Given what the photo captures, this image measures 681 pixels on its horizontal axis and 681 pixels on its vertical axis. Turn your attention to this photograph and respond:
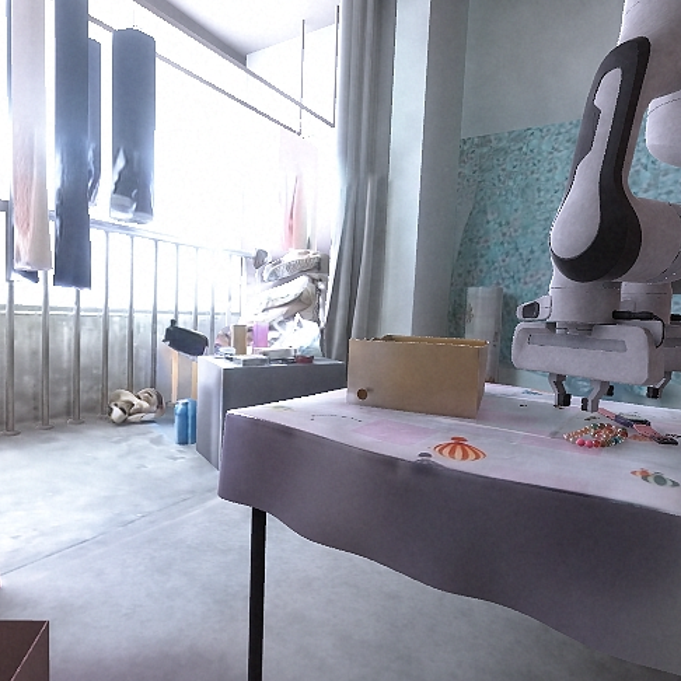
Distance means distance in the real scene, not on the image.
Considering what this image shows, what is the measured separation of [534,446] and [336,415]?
29.1cm

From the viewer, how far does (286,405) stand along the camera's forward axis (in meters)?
0.778

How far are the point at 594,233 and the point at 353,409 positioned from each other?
0.450 metres

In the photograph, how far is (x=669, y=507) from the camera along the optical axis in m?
0.402

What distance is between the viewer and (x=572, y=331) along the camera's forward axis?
61.6 cm

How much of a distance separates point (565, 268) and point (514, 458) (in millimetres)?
232

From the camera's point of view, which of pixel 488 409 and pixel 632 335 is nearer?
pixel 632 335

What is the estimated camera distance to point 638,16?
0.508m

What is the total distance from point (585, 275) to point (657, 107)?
1.587 ft

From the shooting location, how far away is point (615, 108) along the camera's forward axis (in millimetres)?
484

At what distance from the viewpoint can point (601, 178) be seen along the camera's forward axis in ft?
1.588

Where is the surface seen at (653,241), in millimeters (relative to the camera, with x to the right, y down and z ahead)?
(333, -104, 484)

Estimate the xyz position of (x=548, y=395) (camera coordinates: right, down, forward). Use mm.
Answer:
(471, 126, 1025)

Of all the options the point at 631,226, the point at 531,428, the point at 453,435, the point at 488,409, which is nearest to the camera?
the point at 631,226

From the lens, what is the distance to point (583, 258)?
492mm

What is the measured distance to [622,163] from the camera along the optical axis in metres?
0.478

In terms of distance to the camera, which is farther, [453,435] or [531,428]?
[531,428]
